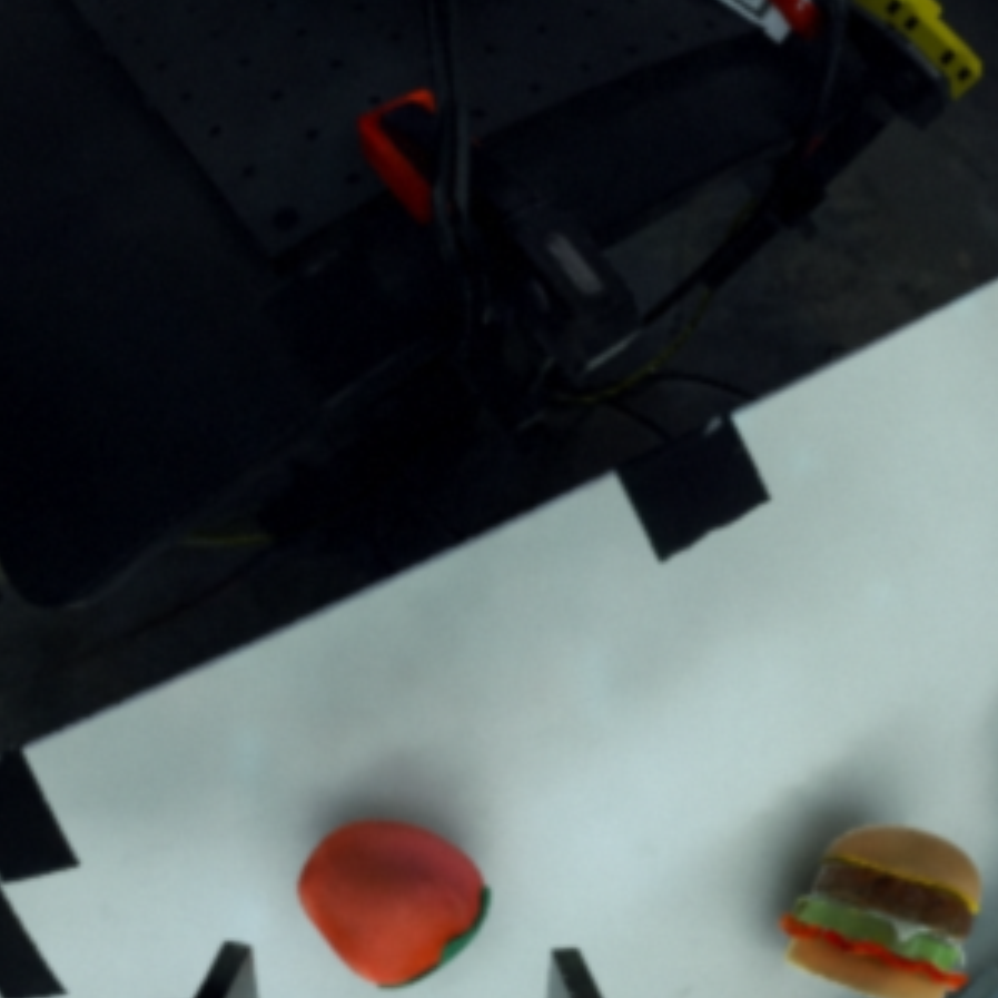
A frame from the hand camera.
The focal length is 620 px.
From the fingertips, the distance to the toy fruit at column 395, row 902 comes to 2 cm.
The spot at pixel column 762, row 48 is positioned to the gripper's right.
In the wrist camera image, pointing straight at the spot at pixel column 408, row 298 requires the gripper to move up.
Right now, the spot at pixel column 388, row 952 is 1 cm from the gripper tips.
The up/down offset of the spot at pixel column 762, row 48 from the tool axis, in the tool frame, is 34 cm up.
